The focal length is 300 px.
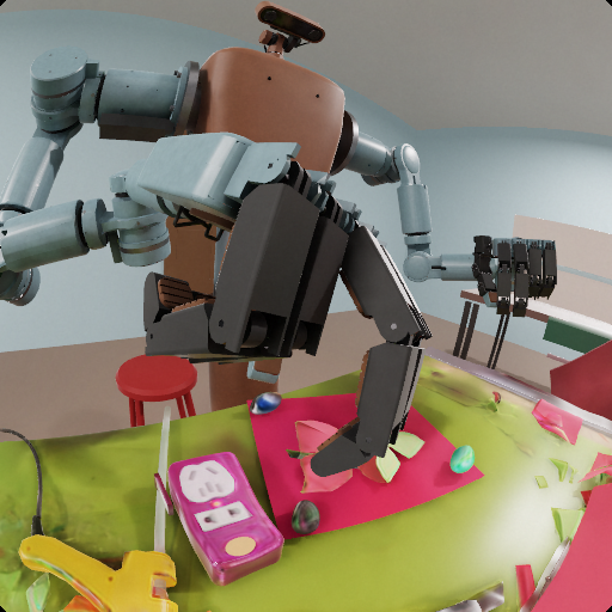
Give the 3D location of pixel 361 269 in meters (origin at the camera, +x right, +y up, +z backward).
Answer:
(0.023, 0.015, -0.120)

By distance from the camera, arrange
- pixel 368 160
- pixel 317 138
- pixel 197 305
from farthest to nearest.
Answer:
1. pixel 368 160
2. pixel 317 138
3. pixel 197 305

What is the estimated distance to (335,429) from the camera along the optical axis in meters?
0.302

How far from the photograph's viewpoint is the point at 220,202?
9.8cm

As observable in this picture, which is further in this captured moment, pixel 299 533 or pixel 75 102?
pixel 75 102

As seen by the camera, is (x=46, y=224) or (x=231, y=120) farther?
(x=231, y=120)

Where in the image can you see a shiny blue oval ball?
[258,407]

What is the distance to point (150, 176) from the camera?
0.123 metres

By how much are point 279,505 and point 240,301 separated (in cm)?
19.9

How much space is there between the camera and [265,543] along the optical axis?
0.137m

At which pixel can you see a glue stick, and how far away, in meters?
(164, 439), 0.240 meters

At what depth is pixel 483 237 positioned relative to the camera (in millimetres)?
441

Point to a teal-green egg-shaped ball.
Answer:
(458, 465)

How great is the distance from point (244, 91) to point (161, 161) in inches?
14.45

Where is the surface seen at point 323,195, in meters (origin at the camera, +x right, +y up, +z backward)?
(0.006, 0.041, -0.104)

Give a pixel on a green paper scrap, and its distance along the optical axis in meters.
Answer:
(561, 515), 0.153 meters

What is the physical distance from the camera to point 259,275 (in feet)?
0.269

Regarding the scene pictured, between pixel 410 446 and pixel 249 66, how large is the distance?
1.887 ft

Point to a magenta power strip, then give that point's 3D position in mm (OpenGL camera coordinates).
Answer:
[210,512], at (-62, -134, -153)

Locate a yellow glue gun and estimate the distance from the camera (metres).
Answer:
[133, 586], 0.092 metres

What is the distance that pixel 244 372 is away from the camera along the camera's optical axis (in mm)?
545

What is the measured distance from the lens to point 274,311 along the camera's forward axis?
0.090 m

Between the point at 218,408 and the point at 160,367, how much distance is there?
0.609m
